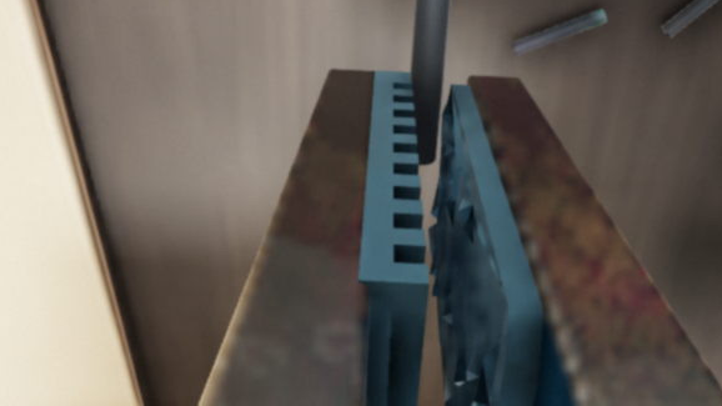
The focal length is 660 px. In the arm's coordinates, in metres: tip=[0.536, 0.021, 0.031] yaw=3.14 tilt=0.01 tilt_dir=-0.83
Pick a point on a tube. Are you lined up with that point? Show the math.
Tube: pixel (595, 19)
Going straight down, the gripper lands at: (406, 3)
Gap right in the image ≈ 0.046 m
Gap up in the image ≈ -0.001 m
Image right, in the arm's axes = (cos(yaw), sin(yaw)) = (cos(3.14), sin(3.14)) = (-1.000, 0.002)
Image up, in the arm's axes = (-sin(yaw), cos(yaw)) = (-0.002, -1.000)
Move = gap right × image right + gap up × image up = 0.046 × (-1.000, 0.002) + (-0.001) × (-0.002, -1.000) = (-0.046, 0.001) m
Target = tip + move = (0.536, 0.021) + (-0.046, 0.001) = (0.490, 0.022) m
Length of the move = √((-0.046)² + 0.001²) = 0.046 m
Lined up (within 0.02 m)? 0.046 ≥ 0.02, so no
